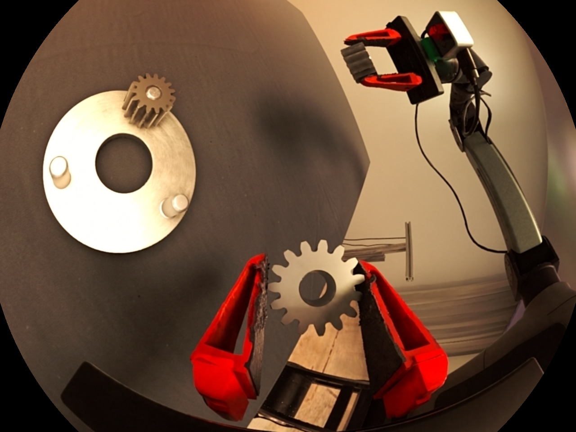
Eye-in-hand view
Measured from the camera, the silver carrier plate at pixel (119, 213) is 11.4 centimetres away.
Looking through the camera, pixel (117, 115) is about 11.3 centimetres away.
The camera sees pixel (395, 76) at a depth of 15.9 centimetres.
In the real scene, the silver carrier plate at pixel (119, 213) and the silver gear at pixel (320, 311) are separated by 14.5 centimetres, point to point.
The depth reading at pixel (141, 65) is 13.2 centimetres.
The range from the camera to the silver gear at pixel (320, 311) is 7.9 centimetres.
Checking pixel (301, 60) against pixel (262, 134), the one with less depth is pixel (262, 134).
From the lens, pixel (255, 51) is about 30.1 centimetres away.
